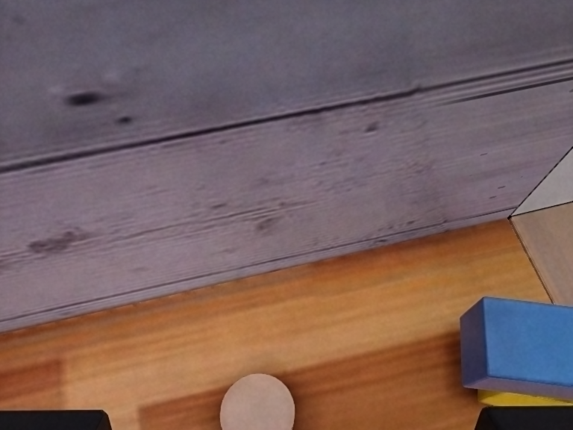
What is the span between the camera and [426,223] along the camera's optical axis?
23.2 centimetres

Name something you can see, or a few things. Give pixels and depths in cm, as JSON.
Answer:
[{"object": "blue rectangular block", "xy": [512, 341], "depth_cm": 17.0}]

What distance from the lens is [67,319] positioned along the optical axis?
0.228 m

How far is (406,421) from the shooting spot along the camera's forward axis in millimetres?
210

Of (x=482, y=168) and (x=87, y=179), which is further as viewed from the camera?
(x=482, y=168)

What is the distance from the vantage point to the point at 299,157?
154mm

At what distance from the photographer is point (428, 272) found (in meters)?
0.240

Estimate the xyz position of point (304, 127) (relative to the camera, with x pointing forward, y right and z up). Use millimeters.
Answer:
(141, 5, 25)

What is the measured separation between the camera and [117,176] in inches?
5.51

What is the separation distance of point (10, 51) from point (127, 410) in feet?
0.537

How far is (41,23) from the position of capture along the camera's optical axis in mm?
92

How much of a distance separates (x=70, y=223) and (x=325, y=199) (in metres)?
0.088

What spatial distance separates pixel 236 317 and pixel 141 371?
0.047 meters

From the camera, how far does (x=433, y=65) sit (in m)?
0.131

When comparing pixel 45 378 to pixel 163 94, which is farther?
pixel 45 378

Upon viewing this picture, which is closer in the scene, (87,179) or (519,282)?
(87,179)

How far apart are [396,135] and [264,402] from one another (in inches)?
4.28

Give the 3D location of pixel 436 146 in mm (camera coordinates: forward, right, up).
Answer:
(169, 51, 23)
